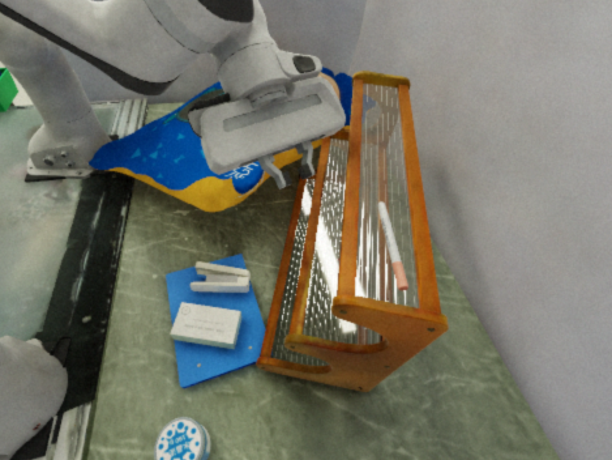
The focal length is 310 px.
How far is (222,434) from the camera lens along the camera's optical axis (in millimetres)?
478

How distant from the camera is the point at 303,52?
102.9 cm

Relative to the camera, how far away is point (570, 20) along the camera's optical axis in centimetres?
42.9

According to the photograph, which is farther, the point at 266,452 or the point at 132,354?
the point at 132,354

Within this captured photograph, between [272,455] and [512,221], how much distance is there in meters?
0.540

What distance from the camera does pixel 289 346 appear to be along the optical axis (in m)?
0.421

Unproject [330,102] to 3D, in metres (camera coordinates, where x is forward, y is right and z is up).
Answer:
(0.424, 0.028, 0.176)

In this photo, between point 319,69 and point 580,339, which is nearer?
point 319,69

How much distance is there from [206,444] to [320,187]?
1.487 feet

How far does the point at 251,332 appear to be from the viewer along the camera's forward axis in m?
0.564

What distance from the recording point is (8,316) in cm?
53.4

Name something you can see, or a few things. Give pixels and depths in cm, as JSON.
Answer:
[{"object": "small white box", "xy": [202, 332], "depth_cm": 52.3}, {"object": "brown wooden shelf rack", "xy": [312, 318], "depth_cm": 44.7}, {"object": "small cream stapler", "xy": [229, 276], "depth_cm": 59.7}]

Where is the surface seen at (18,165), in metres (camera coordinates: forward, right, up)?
(0.767, -0.787, 0.176)

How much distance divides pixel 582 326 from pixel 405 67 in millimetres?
662

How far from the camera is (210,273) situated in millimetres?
602

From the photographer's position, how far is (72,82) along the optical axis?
25.11 inches

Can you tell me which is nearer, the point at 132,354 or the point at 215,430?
the point at 215,430

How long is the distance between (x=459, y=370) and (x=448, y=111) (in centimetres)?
50.5
